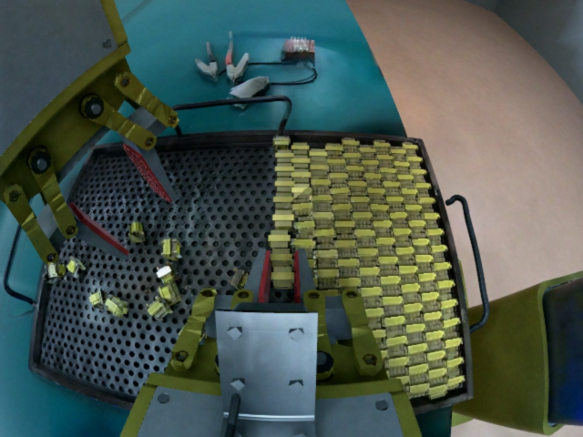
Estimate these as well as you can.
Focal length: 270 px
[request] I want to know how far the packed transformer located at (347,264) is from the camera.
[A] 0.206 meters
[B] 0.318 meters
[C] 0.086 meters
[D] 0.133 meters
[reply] [A]
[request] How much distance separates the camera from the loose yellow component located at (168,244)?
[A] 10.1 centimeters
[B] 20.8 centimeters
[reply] [B]
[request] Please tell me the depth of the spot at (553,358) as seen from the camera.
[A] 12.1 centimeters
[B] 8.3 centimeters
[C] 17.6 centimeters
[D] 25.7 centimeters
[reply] [A]
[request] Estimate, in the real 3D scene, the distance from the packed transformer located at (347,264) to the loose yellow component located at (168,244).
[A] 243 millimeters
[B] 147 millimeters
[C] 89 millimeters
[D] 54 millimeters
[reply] [B]
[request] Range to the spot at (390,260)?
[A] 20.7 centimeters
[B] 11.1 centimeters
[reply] [A]
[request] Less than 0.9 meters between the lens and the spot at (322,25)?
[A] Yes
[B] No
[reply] [A]
